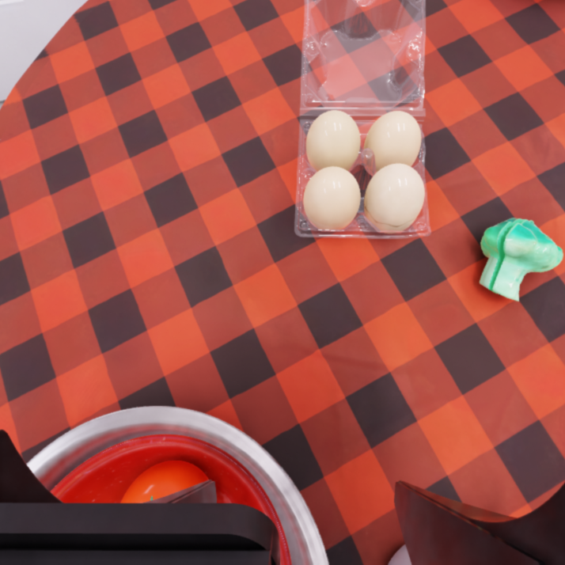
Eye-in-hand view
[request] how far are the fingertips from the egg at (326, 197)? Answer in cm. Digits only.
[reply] 16.9
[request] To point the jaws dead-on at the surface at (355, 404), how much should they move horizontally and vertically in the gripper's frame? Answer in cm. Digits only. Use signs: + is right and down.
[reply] +3.9, +4.6
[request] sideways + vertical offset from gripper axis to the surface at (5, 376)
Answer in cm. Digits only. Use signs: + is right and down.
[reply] -24.7, +3.5
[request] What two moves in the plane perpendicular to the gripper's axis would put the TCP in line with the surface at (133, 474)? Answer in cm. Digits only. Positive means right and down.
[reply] -12.1, +7.9
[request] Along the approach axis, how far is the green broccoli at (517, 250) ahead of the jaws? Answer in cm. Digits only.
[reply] 12.1
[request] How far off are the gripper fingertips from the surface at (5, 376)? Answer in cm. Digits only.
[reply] 28.0
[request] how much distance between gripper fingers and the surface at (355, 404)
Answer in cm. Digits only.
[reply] 12.4
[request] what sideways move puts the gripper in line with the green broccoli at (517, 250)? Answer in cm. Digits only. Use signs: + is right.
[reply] +15.1
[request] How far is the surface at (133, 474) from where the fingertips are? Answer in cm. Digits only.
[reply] 16.3
